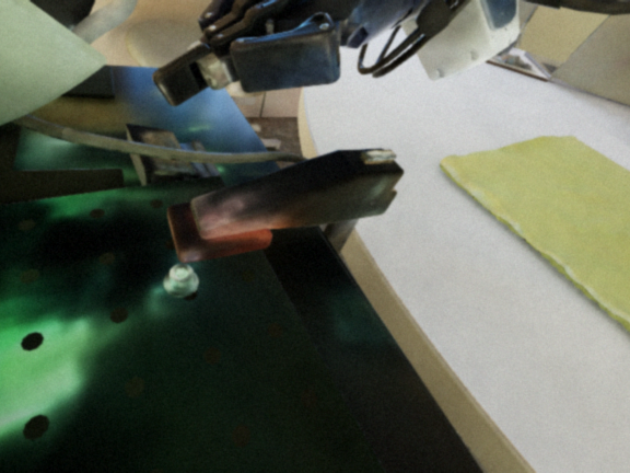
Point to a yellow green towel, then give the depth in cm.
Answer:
(615,231), 39.6 cm

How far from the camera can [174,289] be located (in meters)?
0.119

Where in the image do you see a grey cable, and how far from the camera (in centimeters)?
(105, 143), 10.7 centimeters

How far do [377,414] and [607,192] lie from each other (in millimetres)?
498

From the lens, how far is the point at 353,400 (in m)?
0.130

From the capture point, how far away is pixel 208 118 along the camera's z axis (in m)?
0.232

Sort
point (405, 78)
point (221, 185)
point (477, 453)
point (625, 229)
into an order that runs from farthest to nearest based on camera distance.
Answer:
point (405, 78)
point (625, 229)
point (477, 453)
point (221, 185)

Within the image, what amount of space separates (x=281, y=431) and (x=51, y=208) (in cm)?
12.7

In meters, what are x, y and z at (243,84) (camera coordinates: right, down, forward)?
(-0.044, -0.089, 0.187)

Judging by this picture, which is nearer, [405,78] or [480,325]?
[480,325]

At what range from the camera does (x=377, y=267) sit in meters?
0.254

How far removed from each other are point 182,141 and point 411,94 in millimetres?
434

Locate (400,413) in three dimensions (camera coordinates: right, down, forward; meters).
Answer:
(0.032, 0.069, 0.133)

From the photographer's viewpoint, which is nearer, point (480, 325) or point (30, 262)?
point (30, 262)

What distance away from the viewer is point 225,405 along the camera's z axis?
10.0 centimetres

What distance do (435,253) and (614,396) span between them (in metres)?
0.140

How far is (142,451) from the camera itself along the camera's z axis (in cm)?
8.5

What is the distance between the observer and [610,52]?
778 mm

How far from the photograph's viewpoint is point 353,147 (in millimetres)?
367
